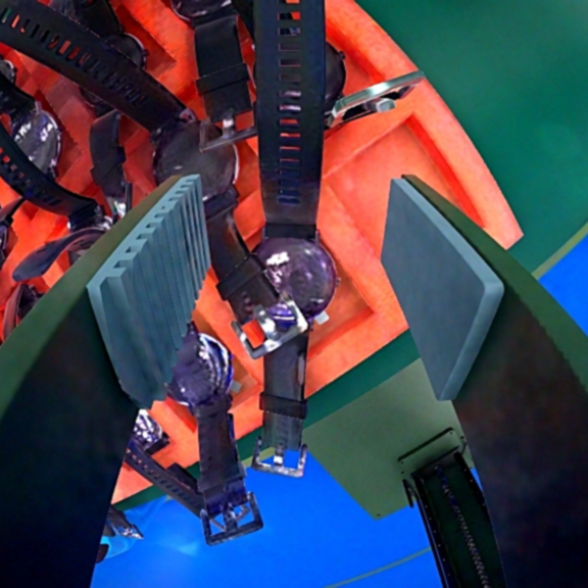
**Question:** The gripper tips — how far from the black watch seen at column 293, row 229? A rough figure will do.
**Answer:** 3 inches

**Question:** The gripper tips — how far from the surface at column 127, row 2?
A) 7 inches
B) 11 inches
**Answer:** A

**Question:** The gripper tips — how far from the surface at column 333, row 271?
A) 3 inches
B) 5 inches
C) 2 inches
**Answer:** A

